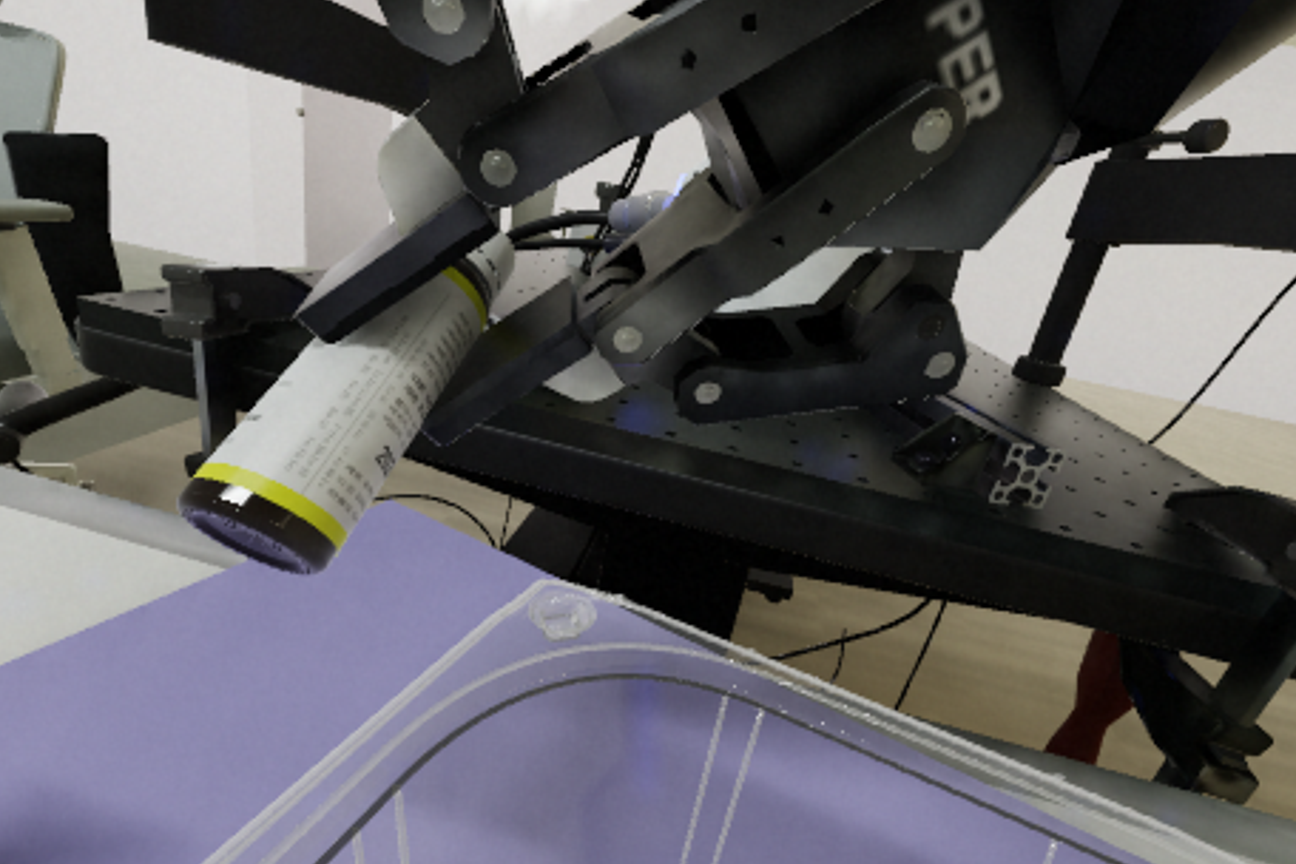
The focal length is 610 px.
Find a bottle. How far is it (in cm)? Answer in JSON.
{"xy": [294, 490], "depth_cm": 9.0}
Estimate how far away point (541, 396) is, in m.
0.299
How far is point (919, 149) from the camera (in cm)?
9.1
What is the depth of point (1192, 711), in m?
0.272
